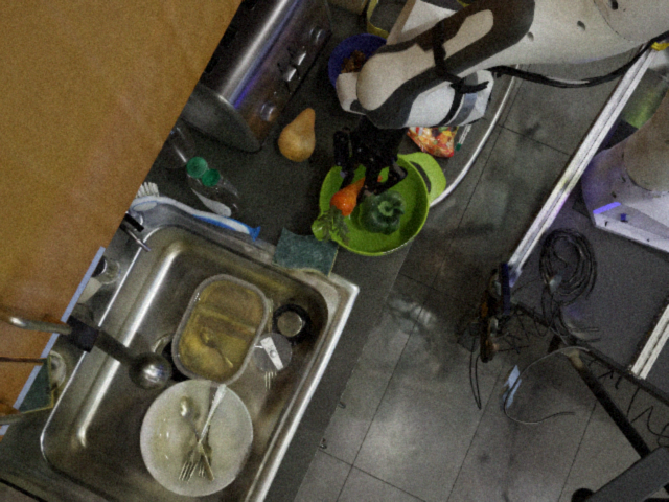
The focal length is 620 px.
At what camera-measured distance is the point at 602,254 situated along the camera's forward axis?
1.11 m

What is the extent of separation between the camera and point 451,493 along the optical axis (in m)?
1.87

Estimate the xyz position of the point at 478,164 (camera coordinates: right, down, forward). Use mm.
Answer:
(477, -286, 2066)

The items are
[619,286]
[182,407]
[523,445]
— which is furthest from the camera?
[523,445]

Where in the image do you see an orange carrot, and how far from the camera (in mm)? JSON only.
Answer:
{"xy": [344, 196], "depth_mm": 1005}

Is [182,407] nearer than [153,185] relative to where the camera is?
No

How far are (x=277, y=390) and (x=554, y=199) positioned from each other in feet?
2.08

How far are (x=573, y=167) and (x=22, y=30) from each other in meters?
0.95

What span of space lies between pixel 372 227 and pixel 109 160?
558 millimetres

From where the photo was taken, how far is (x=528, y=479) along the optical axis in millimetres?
1876

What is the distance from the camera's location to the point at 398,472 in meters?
1.88

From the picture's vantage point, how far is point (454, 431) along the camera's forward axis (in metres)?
1.91

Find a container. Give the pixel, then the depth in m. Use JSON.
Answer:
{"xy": [211, 347], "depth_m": 1.205}

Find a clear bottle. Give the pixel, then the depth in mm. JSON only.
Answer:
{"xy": [225, 192], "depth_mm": 1019}

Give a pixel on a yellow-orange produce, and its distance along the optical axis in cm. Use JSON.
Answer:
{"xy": [296, 146], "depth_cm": 111.9}

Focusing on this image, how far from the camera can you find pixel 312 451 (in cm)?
107.8

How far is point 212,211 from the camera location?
1.16 metres

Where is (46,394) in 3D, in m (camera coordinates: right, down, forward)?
(-0.502, 0.250, 1.084)

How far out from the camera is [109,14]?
49.2 centimetres

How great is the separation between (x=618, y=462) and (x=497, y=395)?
40.7 centimetres

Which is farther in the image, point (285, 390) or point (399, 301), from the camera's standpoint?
point (399, 301)
